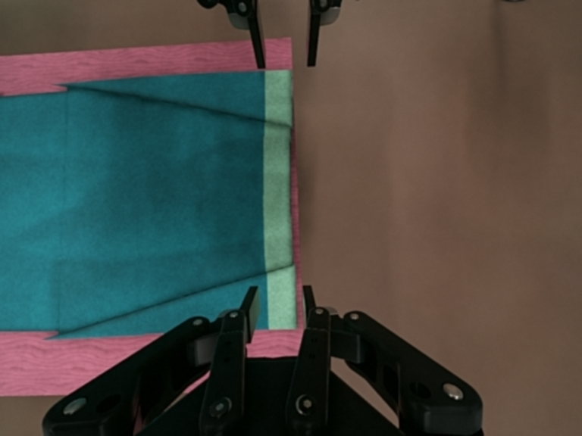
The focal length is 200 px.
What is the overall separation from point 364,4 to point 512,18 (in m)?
0.221

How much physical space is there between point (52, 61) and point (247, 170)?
250 millimetres

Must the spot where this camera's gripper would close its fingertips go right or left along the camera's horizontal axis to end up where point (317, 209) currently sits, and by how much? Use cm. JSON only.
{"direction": "right", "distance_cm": 4.6}

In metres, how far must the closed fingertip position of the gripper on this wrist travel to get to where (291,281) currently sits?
0.031

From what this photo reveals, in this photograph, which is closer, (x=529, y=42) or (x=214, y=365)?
(x=214, y=365)

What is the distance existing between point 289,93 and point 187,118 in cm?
10.7

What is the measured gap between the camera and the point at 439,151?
29.8 centimetres

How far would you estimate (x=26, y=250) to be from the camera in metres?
0.204

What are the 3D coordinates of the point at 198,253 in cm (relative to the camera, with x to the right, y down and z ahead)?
(-9.1, 3.5, 19.8)

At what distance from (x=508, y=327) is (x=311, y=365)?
381 mm

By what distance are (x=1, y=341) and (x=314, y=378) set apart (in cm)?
34.2

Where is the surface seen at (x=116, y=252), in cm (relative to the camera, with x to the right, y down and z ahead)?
(-17.5, 3.5, 20.1)

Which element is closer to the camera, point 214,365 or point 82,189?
point 214,365

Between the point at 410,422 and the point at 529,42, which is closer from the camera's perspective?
the point at 410,422

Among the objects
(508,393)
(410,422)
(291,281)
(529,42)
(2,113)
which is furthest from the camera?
(529,42)

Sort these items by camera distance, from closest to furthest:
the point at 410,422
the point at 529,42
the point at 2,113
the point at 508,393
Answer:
the point at 410,422 → the point at 2,113 → the point at 508,393 → the point at 529,42

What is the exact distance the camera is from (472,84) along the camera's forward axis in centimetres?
29.8

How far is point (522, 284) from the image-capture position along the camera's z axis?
11.23 inches

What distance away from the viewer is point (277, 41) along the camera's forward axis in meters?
0.212

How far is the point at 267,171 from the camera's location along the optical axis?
7.90 inches

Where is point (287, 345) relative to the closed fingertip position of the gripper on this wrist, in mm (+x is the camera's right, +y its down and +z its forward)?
(3, 62, 36)

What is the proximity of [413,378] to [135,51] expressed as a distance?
1.147 ft

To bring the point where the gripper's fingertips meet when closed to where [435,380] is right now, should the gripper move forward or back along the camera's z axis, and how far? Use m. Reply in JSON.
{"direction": "back", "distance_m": 0.091}

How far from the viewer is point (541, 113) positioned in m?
0.294

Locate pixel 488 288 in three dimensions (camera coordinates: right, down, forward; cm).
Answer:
(28.3, 10.1, 28.7)

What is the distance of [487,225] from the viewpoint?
291mm

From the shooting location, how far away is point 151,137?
0.676ft
